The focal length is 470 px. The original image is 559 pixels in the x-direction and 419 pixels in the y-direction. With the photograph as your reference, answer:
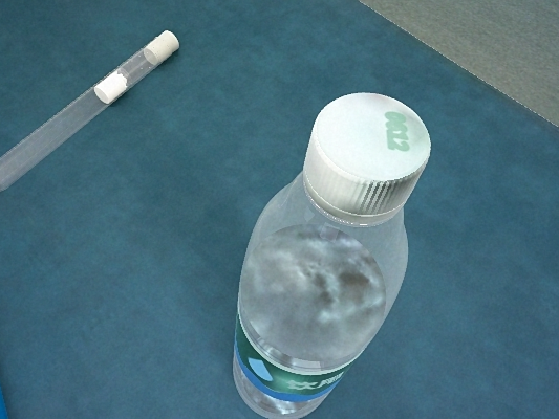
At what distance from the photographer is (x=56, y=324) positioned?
0.32 m

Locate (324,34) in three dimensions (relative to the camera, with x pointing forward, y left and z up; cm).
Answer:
(49.1, -4.7, 18.2)

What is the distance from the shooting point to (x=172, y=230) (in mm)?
360

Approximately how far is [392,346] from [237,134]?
215mm

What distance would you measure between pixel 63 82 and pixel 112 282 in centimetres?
21.0

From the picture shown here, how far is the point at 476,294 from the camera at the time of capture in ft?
1.15

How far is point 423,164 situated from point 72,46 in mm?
434

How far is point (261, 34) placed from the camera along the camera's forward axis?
0.48 meters

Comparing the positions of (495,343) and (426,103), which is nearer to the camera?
(495,343)

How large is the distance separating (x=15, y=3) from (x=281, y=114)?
1.007 feet

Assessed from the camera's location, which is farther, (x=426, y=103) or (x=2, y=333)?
(x=426, y=103)

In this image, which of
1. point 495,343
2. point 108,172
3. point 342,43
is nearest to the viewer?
point 495,343

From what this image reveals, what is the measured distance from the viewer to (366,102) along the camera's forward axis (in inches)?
5.27

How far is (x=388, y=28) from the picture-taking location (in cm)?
50.2

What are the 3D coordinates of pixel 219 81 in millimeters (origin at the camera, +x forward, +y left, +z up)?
(446, 57, 121)

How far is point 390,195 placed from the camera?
0.13 m

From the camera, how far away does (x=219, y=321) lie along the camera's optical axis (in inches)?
12.85
